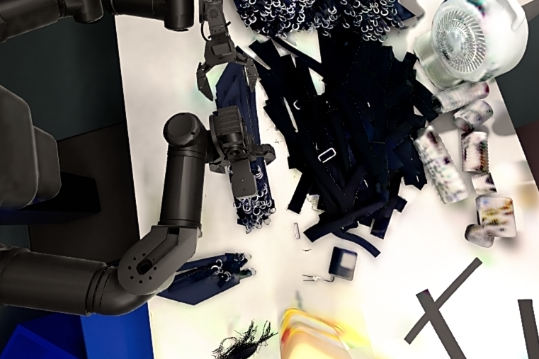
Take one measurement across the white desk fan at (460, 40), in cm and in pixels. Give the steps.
Physical size ≈ 30.2 cm
Endpoints: (418, 59), (524, 14)
Size in the image = sqrt((524 - 418)^2 + (59 - 14)^2) = 115 px
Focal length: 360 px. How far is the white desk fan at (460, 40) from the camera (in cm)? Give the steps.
Distance from the camera = focal length * physical size / size in the image = 360 * 30.2 / 115 = 94.5 cm
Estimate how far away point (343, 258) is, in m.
0.976
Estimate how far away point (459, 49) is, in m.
0.992
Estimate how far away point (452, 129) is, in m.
1.078
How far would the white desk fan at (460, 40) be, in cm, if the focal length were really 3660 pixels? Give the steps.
Distance from the camera = focal length * physical size / size in the image = 3660 * 30.2 / 115 = 961.1 cm
